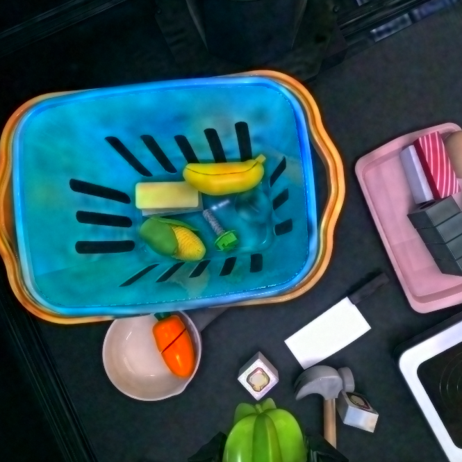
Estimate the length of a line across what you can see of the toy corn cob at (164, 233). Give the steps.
Actual span ≈ 4.5 cm
Opposite edges: (150, 247), (178, 221)
Apparent span = √((178 - 150)² + (247 - 221)²) = 38 px
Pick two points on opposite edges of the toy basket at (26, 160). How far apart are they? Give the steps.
Actual span ≈ 18.3 cm
Opposite edges: (156, 81), (180, 310)
Apparent span = √((180 - 156)² + (310 - 81)²) = 230 px
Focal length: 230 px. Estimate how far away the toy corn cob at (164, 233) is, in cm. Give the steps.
Distance = focal length · actual span / apparent span = 230 · 4.5 / 38 = 27.2 cm
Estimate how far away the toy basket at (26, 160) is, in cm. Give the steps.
Distance = focal length · actual span / apparent span = 230 · 18.3 / 230 = 18.3 cm
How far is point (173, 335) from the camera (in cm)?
27.5
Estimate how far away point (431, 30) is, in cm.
31.9
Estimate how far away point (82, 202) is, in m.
0.24
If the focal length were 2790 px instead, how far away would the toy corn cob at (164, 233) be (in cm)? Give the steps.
Distance = focal length · actual span / apparent span = 2790 · 4.5 / 38 = 330.4 cm
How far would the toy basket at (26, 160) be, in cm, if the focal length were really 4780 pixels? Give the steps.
Distance = focal length · actual span / apparent span = 4780 · 18.3 / 230 = 380.3 cm
